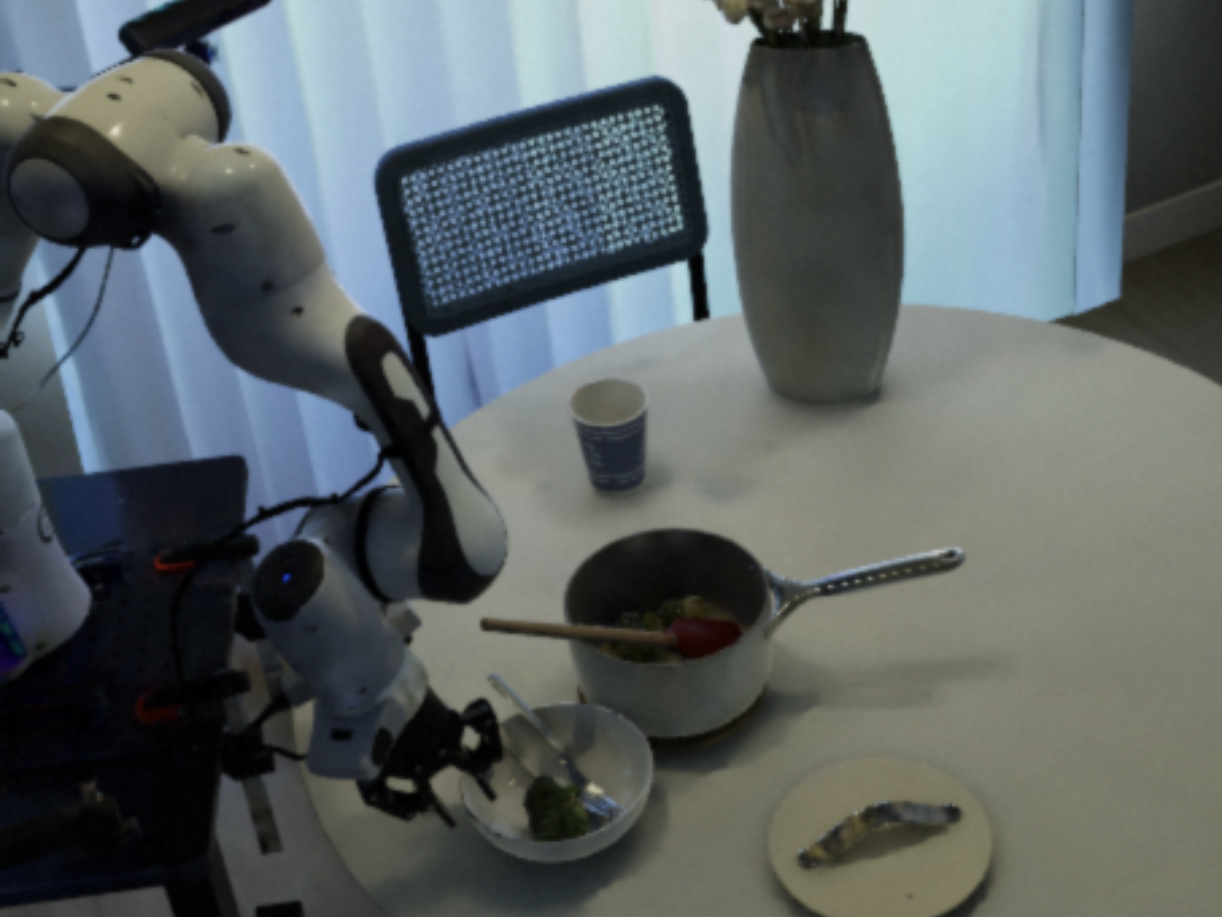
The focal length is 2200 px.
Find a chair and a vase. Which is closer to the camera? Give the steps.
Chair: pixel (694, 219), depth ≈ 310.4 cm
Vase: pixel (807, 128), depth ≈ 231.6 cm
Depths: 231.6 < 310.4
Closer: vase
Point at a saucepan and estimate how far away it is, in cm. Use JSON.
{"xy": [648, 570], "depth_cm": 221.6}
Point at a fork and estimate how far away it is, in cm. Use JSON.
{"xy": [589, 791], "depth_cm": 205.0}
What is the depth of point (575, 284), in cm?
306.1
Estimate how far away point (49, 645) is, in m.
2.083
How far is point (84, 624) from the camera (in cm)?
218.1
